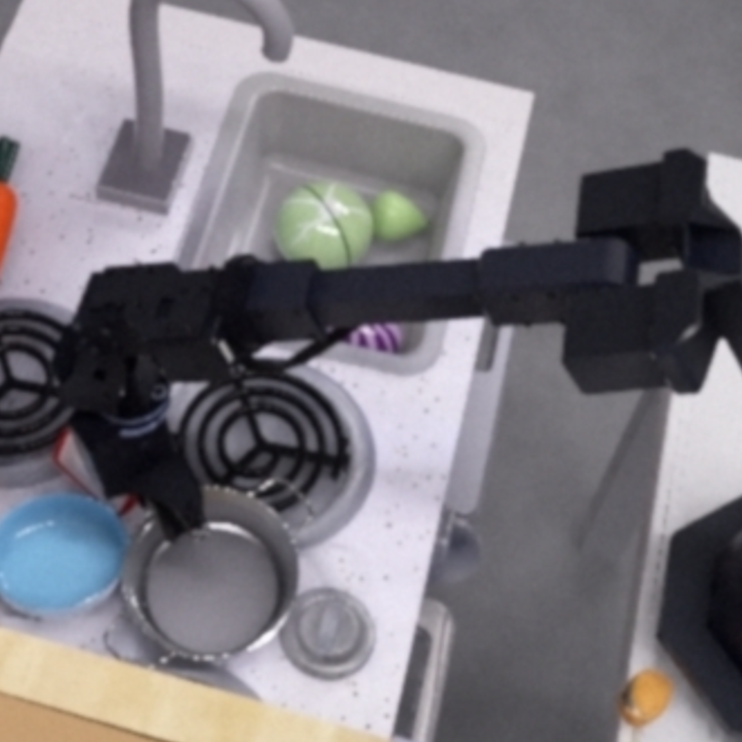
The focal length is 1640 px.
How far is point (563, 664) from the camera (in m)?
1.496
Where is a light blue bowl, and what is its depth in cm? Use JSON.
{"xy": [68, 539], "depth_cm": 96.6}
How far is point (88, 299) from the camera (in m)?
0.815
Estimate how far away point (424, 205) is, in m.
1.212
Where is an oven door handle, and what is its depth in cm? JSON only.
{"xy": [436, 633], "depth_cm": 107.6}
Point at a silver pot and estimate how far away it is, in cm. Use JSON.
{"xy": [238, 581], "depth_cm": 95.1}
